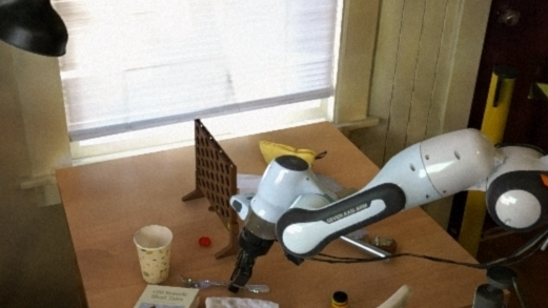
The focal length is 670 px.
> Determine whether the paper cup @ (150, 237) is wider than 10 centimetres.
Nope.
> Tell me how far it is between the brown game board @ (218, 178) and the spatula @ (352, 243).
36 centimetres.
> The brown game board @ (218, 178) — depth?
166 centimetres.
